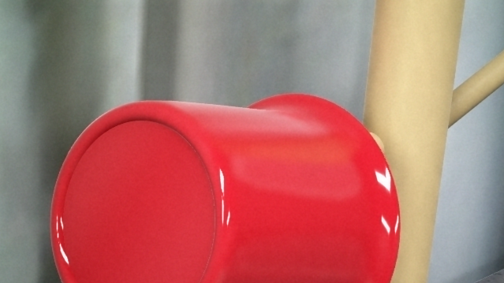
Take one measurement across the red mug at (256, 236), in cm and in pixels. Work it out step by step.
Real span ≈ 9.4 cm
Opposite edges: (52, 246), (400, 229)
Apparent span = √((400 - 52)² + (246 - 229)²) = 348 px
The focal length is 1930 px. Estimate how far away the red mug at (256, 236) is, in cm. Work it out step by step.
Depth = focal length · real span / apparent span = 1930 · 9.4 / 348 = 52.1 cm
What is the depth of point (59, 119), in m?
0.599
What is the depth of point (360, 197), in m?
0.524
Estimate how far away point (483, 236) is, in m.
0.792
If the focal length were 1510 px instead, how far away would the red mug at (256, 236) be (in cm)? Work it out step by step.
Depth = focal length · real span / apparent span = 1510 · 9.4 / 348 = 40.8 cm
